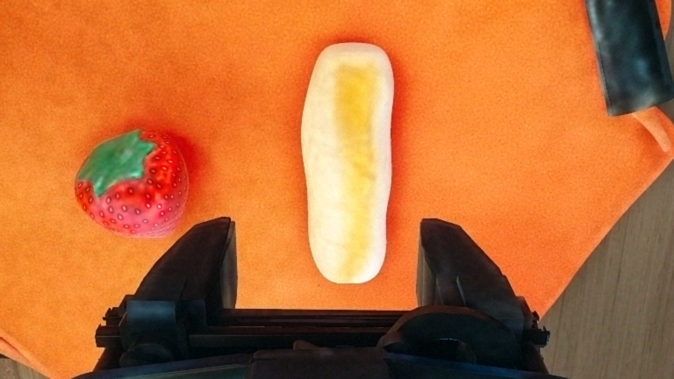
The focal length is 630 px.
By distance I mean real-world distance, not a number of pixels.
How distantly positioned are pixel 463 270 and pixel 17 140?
0.194 metres

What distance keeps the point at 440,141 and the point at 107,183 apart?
12.5 centimetres

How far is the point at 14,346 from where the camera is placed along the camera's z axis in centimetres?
29.3

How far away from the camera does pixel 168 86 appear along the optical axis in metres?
0.243

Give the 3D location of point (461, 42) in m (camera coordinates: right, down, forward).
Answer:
(0.046, -0.054, 0.232)

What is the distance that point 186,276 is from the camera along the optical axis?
148mm

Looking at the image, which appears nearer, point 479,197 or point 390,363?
point 390,363

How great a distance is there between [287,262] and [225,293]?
10.8cm

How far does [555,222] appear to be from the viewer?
25.7 cm

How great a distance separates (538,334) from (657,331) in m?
0.174

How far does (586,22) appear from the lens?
227 mm

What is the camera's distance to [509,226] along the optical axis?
259 mm

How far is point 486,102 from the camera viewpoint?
9.45 inches

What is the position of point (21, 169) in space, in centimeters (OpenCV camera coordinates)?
(-13.0, -0.8, 25.9)

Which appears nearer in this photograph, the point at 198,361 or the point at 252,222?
the point at 198,361

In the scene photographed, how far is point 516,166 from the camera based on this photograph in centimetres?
24.9

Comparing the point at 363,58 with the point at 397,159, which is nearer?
the point at 363,58

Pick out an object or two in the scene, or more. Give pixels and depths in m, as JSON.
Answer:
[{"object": "red strawberry", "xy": [126, 184], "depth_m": 0.222}, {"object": "elongated cream-colored food", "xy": [336, 121], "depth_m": 0.222}]
